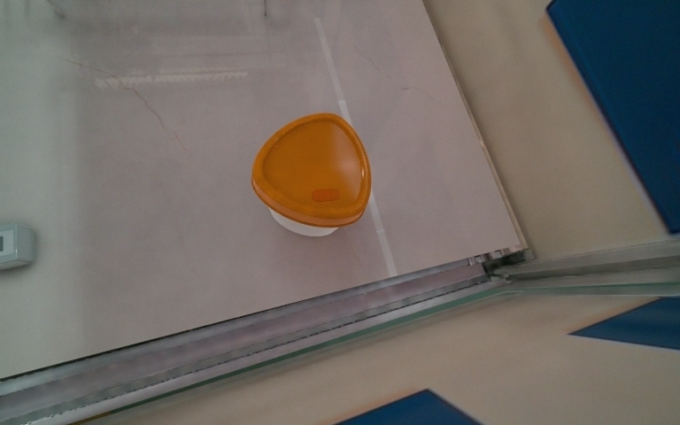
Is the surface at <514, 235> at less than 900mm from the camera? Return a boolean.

True

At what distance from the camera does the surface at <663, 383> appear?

Approximately 119mm

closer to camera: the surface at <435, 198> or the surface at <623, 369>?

The surface at <623, 369>

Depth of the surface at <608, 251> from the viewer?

Approximately 257mm

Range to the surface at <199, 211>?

Approximately 298mm

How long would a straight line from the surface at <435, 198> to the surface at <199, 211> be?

Approximately 275mm

